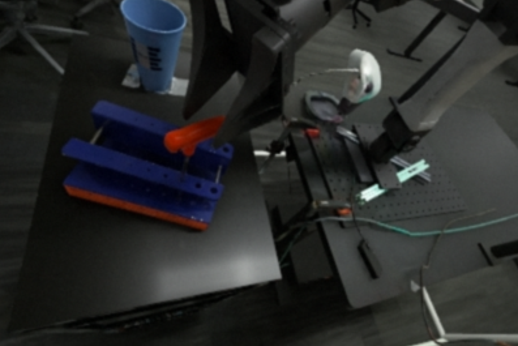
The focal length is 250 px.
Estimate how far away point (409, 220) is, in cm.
64.5
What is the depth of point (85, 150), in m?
0.303
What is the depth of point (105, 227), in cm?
34.2
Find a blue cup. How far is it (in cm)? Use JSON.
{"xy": [155, 41], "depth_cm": 38.6}
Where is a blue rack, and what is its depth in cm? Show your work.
Location: (146, 174)
Edge pixels: (69, 141), (221, 194)
Apparent size = sqrt((221 - 69)**2 + (194 - 141)**2) = 161 px
Physical size ~ 19.0 cm
Depth = focal length * physical size / apparent size = 250 * 19.0 / 161 = 29.5 cm
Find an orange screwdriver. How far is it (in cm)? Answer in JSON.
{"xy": [189, 132], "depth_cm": 25.5}
